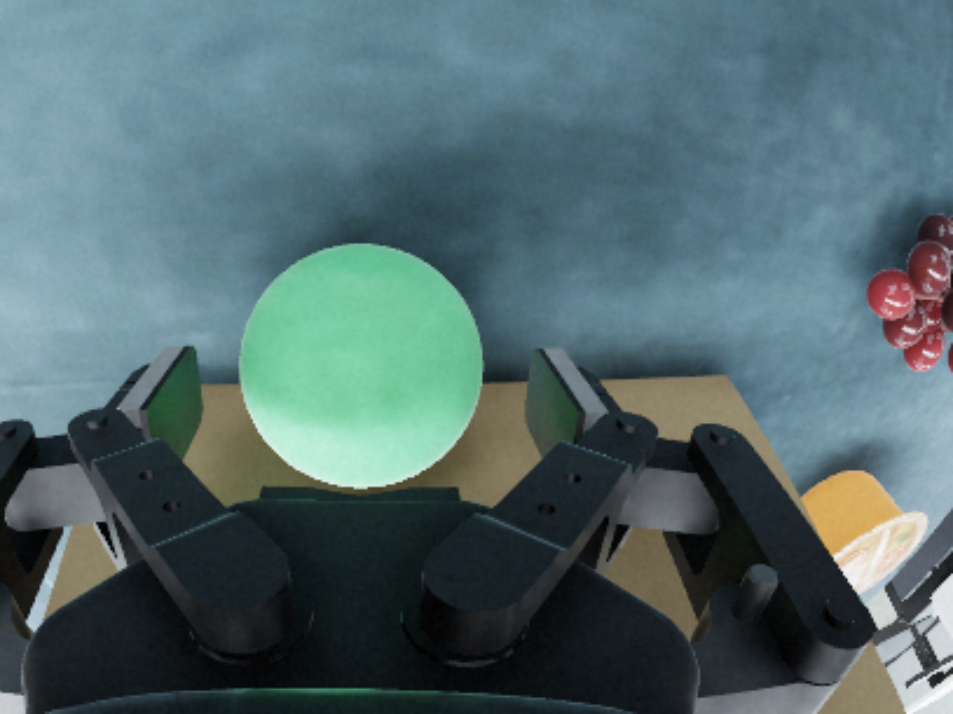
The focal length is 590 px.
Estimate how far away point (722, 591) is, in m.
0.07
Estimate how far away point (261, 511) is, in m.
0.08
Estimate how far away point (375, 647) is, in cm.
6.0
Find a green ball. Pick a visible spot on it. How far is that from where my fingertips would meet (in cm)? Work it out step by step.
Where the fingertips would meet: pixel (363, 371), depth ~ 15.5 cm
Green ball: pixel (354, 335), depth ~ 12.4 cm
Forward = object depth - fingertip depth = 12.4 - 15.5 = -3.1 cm
Right of the fingertips ~ 0.0 cm
Down from the fingertips ~ -0.9 cm
Straight-line distance = sqrt(forward**2 + right**2 + down**2) = sqrt((-3.1)**2 + 0.0**2 + (-0.9)**2) = 3.2 cm
